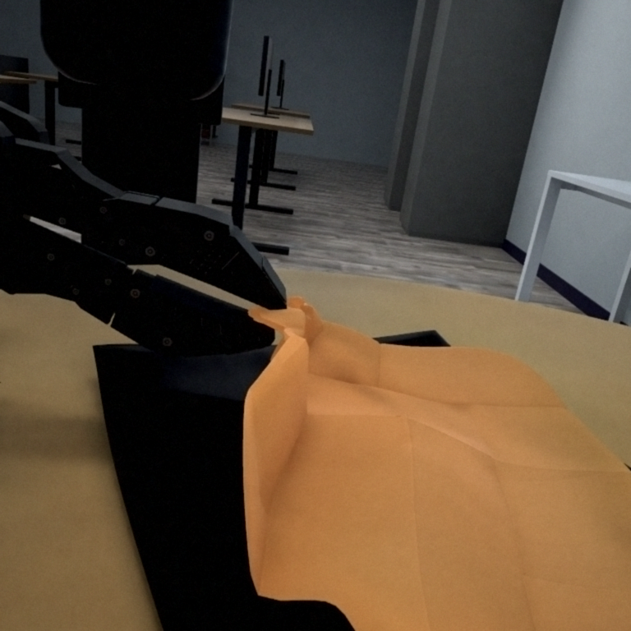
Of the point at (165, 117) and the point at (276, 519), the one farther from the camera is the point at (165, 117).
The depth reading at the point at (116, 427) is 28.4cm.
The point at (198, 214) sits 27.0cm from the camera.
